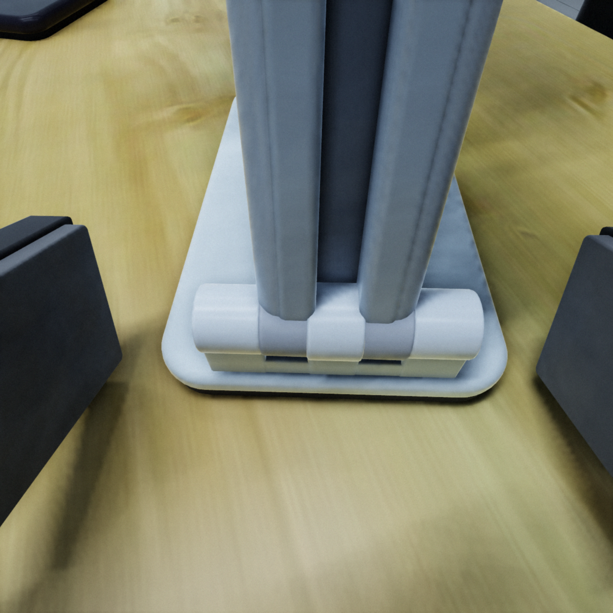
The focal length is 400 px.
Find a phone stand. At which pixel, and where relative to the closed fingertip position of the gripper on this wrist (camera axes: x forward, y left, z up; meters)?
(341, 111), offset (-0.023, 0.000, 0.022)

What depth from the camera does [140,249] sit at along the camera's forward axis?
4.00 inches

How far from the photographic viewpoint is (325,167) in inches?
1.97

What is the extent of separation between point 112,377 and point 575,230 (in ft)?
0.385

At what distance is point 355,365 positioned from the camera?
2.67 inches

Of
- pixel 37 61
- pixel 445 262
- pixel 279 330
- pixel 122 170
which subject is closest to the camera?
pixel 279 330

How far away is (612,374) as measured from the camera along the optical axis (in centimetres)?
5.4

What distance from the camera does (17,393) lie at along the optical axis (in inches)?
1.95

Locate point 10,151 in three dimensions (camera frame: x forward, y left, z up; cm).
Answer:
(12.9, 9.7, 5.1)

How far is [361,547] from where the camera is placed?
6.2 centimetres

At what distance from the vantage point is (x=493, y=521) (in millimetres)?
64

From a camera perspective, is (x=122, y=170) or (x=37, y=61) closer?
(x=122, y=170)

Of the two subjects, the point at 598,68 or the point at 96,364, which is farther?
the point at 598,68

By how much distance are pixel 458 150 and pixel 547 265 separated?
0.070 metres

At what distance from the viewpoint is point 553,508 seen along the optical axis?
65mm

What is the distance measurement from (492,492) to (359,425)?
24 millimetres

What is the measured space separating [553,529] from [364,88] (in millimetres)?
71

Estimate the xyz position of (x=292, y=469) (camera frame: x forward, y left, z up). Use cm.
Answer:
(6.9, 0.2, -2.8)
